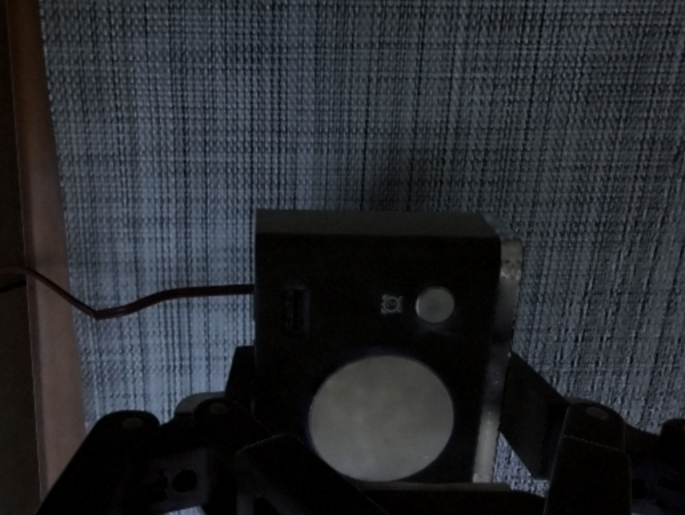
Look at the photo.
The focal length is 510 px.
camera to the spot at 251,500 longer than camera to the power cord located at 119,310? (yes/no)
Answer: No
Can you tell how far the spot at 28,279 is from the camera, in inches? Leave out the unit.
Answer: 8.5
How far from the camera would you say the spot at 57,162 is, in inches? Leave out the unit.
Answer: 8.0
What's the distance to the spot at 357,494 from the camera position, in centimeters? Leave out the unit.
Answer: 8.3
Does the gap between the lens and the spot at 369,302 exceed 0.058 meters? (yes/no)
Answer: Yes
